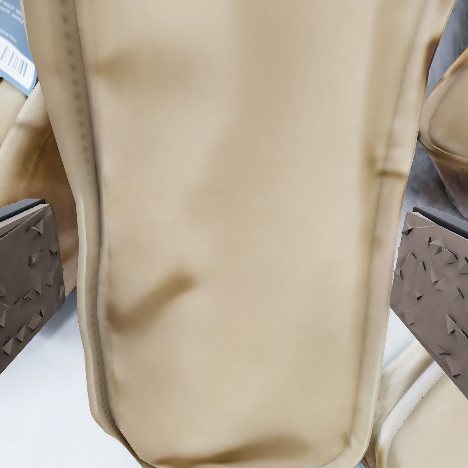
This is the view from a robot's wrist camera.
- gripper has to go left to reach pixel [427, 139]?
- No
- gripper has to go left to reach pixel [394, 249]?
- No
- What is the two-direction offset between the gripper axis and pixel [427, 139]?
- 0.084 m to the right, then 0.023 m up
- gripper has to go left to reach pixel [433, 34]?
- No
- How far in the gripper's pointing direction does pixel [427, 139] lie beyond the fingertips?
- 0.076 m
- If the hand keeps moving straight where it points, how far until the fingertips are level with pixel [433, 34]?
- 0.017 m
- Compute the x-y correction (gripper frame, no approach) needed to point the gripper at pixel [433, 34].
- 0.049 m to the right, then 0.050 m up
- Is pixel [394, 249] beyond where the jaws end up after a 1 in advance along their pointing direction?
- No
